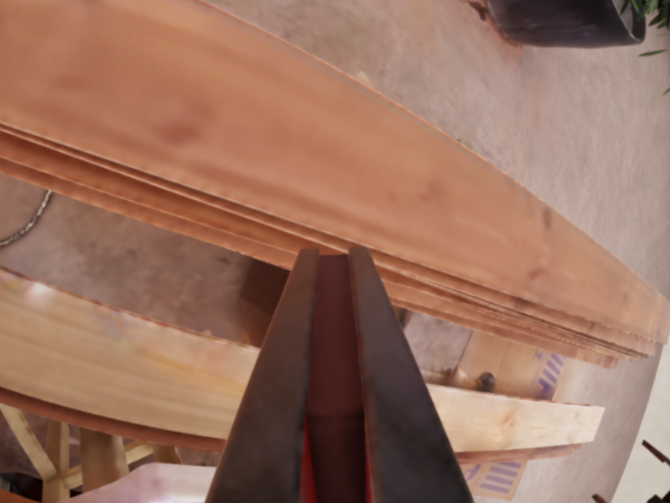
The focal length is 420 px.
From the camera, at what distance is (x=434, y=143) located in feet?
0.753

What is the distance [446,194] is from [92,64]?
7.66 inches

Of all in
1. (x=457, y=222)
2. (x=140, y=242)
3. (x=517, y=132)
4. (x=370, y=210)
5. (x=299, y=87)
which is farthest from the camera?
(x=517, y=132)

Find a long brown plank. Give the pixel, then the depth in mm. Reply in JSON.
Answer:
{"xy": [48, 37], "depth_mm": 122}

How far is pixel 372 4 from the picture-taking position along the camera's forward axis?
101.0 centimetres

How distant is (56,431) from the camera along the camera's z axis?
64.2 centimetres

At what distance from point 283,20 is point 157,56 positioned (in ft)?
2.857

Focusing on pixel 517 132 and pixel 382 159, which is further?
pixel 517 132

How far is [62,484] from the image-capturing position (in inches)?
19.71

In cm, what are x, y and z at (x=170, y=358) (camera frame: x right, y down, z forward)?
(-12.0, 7.8, 28.6)

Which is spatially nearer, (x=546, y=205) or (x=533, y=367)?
(x=546, y=205)

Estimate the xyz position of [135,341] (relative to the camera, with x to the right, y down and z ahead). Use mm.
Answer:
(-141, 64, 271)

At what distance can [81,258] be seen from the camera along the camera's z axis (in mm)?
717

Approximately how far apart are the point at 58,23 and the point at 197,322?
795 mm

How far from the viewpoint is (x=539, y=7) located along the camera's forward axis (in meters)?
1.075

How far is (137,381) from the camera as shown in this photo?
273 mm

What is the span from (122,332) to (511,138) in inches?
56.38

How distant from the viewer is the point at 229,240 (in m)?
0.243
